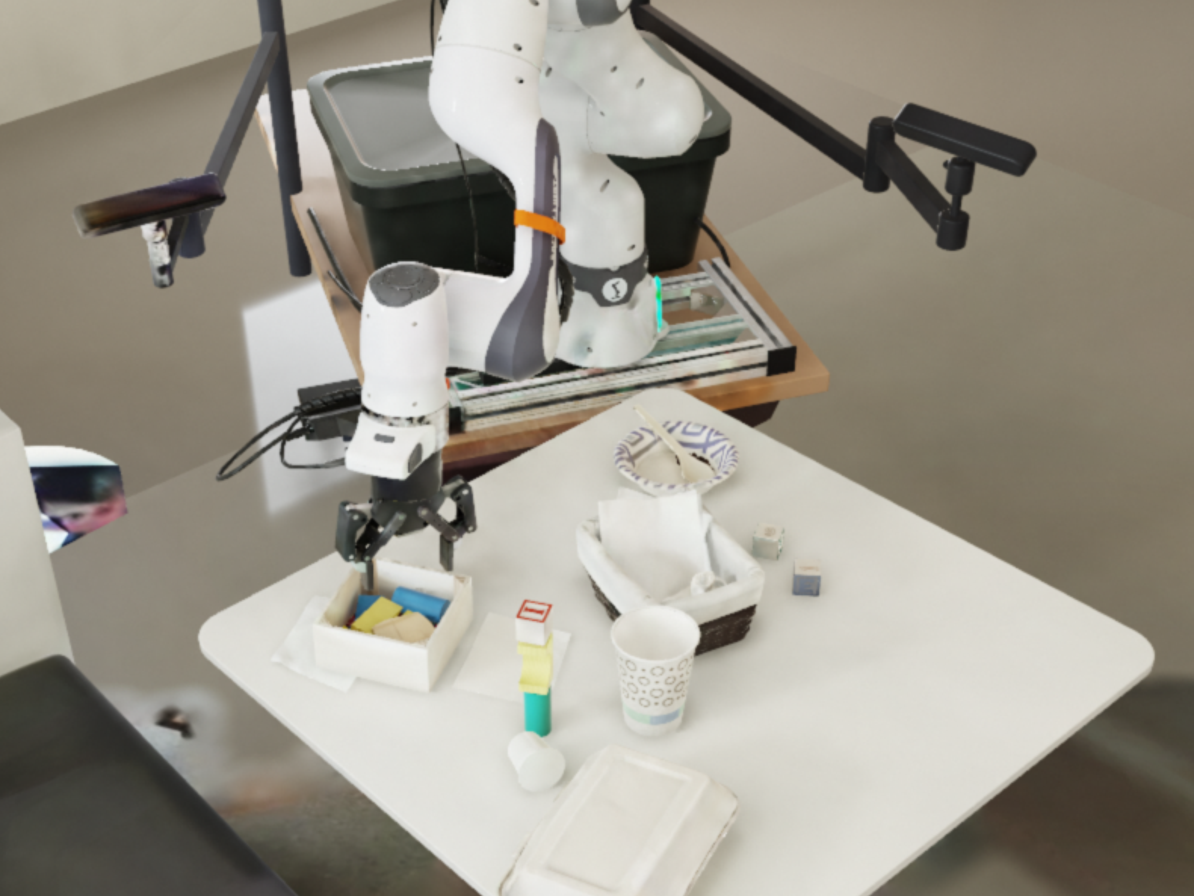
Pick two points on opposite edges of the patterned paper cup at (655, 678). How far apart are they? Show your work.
Actual size ≈ 13.6 cm
Edge pixels: (655, 604), (655, 735)
Size in pixels = 735 - 604 = 131 px
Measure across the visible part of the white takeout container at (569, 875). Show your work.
Actual size ≈ 15.2 cm
Edge pixels: (549, 810), (687, 895)
Size in pixels = sqrt((687 - 549)^2 + (895 - 810)^2) = 162 px
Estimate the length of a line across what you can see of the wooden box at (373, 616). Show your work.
Actual size ≈ 15.2 cm
Edge pixels: (326, 605), (460, 637)
Size in pixels = sqrt((460 - 326)^2 + (637 - 605)^2) = 138 px
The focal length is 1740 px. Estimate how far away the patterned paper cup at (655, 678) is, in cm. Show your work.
Depth = focal length * actual size / size in pixels = 1740 * 13.6 / 131 = 180.6 cm
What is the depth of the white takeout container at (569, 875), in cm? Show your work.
Depth = focal length * actual size / size in pixels = 1740 * 15.2 / 162 = 163.3 cm
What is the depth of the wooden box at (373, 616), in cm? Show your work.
Depth = focal length * actual size / size in pixels = 1740 * 15.2 / 138 = 191.7 cm
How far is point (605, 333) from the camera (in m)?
2.282
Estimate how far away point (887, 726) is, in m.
1.791
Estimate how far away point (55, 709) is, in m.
2.253
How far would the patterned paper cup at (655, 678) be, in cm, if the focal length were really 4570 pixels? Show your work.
Depth = focal length * actual size / size in pixels = 4570 * 13.6 / 131 = 474.4 cm
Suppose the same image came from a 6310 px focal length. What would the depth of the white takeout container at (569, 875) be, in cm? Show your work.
Depth = focal length * actual size / size in pixels = 6310 * 15.2 / 162 = 592.0 cm
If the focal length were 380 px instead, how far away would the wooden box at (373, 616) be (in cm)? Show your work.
Depth = focal length * actual size / size in pixels = 380 * 15.2 / 138 = 41.9 cm
